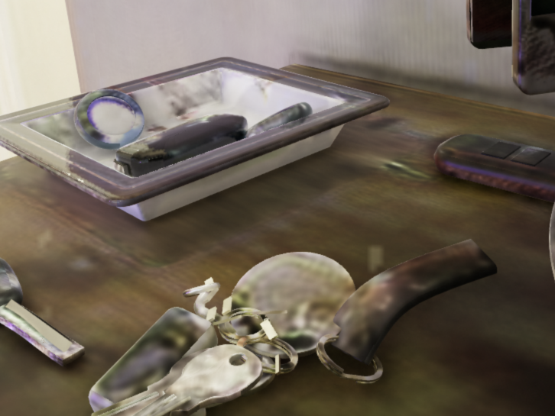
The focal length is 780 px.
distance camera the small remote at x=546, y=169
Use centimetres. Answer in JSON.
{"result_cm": 33.7}

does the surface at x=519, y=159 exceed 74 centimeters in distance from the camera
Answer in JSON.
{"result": false}

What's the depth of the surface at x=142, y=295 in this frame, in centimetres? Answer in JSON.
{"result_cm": 29.2}

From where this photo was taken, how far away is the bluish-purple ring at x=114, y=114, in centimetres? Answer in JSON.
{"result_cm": 41.5}

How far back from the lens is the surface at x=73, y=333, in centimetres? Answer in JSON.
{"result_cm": 27.3}

